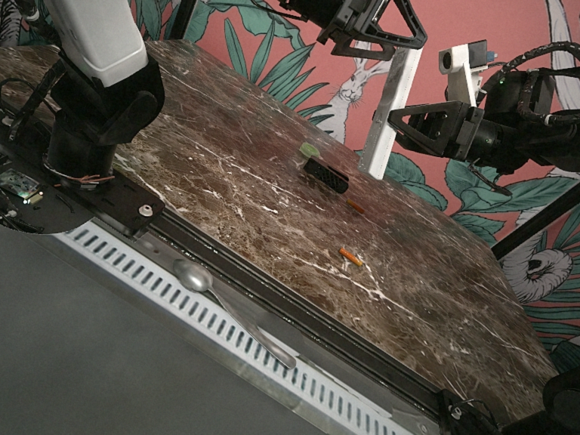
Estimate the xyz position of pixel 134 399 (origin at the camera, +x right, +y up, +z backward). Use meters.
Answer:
(-0.115, -0.136, -0.240)

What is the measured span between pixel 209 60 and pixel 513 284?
42.01 inches

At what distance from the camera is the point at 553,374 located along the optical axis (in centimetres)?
67.7

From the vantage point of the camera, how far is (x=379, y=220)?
760mm

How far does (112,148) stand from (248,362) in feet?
0.844

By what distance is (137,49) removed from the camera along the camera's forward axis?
0.278 metres

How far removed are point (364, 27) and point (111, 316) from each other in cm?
37.2

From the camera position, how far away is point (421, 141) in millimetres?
445

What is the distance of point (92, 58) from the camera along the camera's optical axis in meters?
0.256

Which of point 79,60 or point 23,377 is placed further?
point 79,60

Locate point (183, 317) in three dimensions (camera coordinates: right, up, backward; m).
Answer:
(-0.101, -0.095, -0.312)

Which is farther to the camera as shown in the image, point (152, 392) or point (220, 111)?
point (220, 111)

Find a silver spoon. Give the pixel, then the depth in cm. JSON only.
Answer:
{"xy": [200, 283], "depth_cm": 33.9}

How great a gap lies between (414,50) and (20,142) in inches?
18.26

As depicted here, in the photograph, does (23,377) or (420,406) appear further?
(420,406)

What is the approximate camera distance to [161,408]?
0.247 m

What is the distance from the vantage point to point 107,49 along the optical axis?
0.850ft

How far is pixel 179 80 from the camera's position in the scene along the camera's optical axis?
28.57 inches
